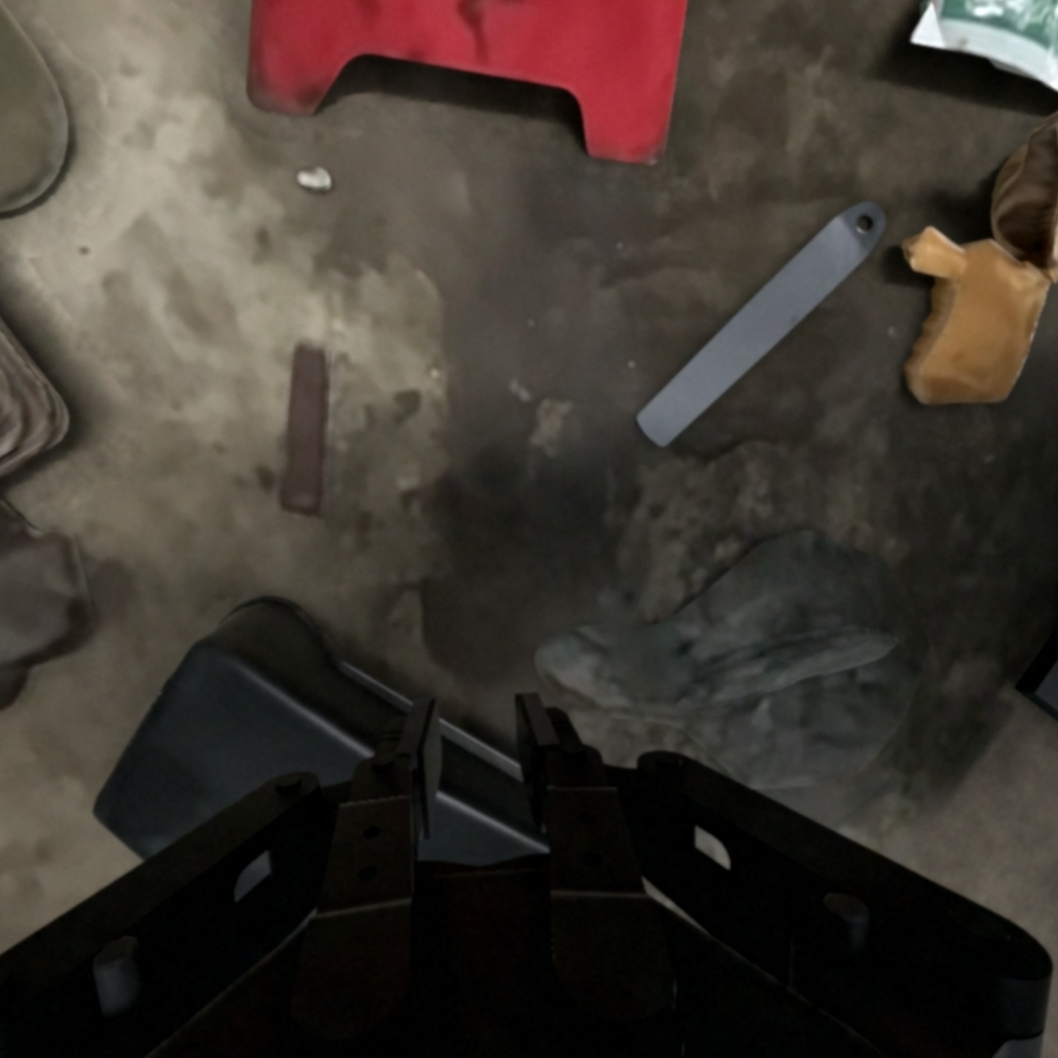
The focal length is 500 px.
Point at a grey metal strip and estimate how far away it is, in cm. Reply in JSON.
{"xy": [769, 322], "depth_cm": 25.6}
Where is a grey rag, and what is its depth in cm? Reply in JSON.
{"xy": [835, 656], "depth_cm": 25.0}
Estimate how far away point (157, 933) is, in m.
0.071
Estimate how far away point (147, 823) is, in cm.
20.2
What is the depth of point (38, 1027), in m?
0.059
